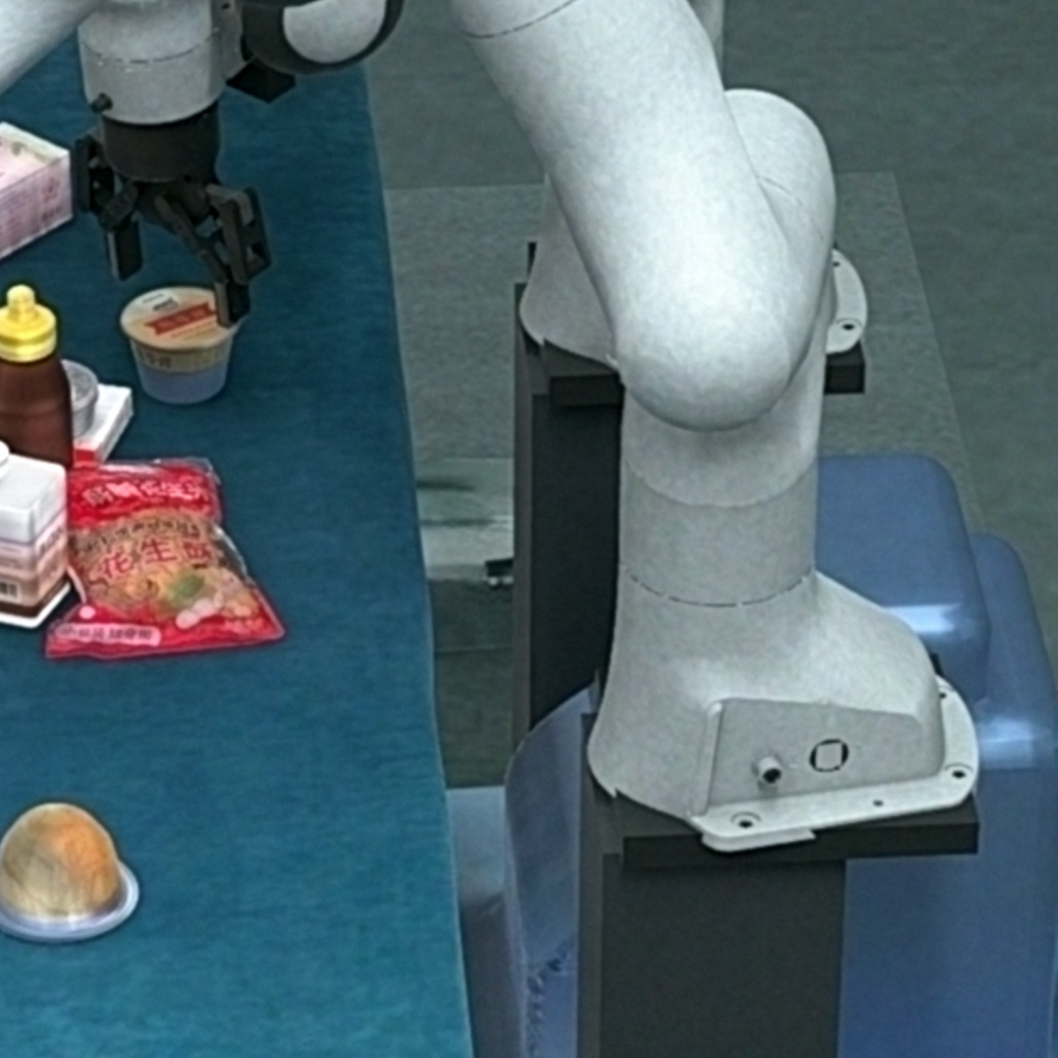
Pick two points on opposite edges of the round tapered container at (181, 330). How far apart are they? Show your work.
True size: about 8.0 cm
Edge pixels: (166, 287), (206, 397)
Size in the image = sqrt((206 - 166)^2 + (397 - 287)^2) = 117 px
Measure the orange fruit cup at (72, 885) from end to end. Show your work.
True size: about 8.2 cm
Edge pixels: (0, 849), (129, 914)
Size in the image = sqrt((129 - 0)^2 + (914 - 849)^2) = 144 px
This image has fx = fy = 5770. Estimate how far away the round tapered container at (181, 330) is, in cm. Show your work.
Distance from the camera = focal length * true size / size in the image = 5770 * 8.0 / 117 = 394.5 cm
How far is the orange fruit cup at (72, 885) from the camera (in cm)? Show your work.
Distance from the camera = focal length * true size / size in the image = 5770 * 8.2 / 144 = 328.6 cm
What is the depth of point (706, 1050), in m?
3.38
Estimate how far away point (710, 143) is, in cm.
307.4
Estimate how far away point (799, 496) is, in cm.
320.8
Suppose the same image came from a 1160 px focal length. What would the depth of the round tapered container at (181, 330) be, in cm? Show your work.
Distance from the camera = focal length * true size / size in the image = 1160 * 8.0 / 117 = 79.3 cm
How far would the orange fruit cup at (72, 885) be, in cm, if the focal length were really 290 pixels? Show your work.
Distance from the camera = focal length * true size / size in the image = 290 * 8.2 / 144 = 16.5 cm
